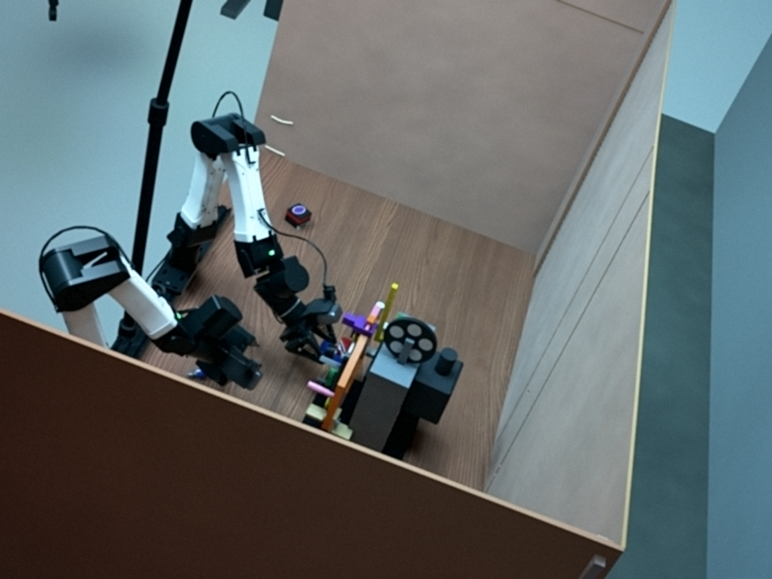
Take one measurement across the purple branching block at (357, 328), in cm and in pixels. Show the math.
True span ≈ 6.6 cm
Edges: (341, 322), (372, 335)
Span in pixels = sqrt((372 - 341)^2 + (335 - 322)^2) = 34 px
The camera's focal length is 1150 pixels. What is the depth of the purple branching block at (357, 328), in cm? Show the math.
Distance from the camera = focal length * true span / span in pixels = 1150 * 6.6 / 34 = 223.2 cm
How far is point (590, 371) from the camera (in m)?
1.723
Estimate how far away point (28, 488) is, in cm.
140.0
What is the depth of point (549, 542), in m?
1.241
